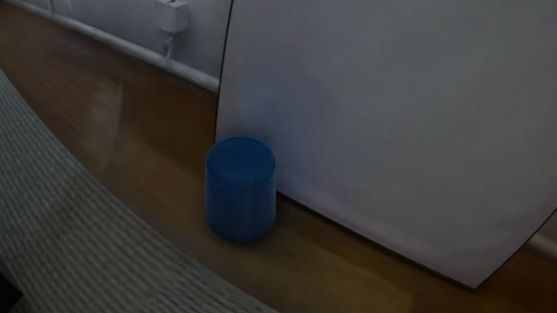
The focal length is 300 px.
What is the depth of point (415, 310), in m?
0.258
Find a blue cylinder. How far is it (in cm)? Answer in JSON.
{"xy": [251, 159], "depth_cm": 24.8}
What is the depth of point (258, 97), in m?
0.272
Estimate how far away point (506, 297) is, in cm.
27.6
